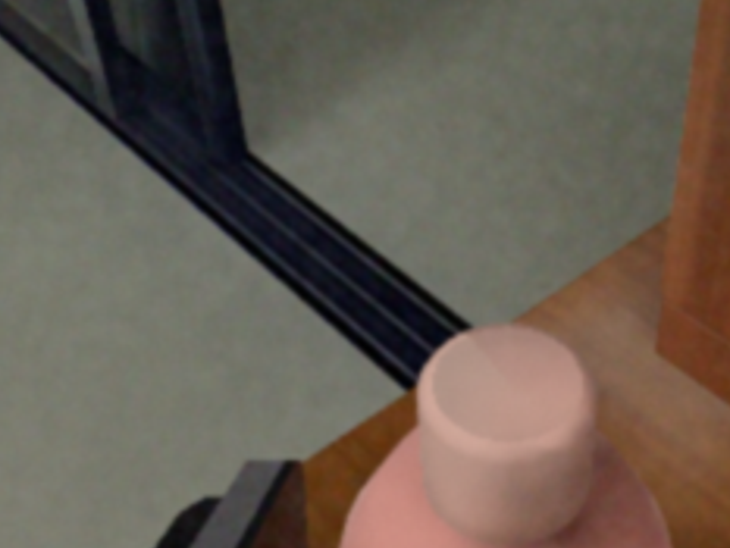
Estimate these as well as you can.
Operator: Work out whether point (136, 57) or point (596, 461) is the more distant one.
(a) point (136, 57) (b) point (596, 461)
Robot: a
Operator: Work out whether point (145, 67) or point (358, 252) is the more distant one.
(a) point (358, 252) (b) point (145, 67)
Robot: b
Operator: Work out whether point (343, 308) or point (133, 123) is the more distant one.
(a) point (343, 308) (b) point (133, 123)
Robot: b
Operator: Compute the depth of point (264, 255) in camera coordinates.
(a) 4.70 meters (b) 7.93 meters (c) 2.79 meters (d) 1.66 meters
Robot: d
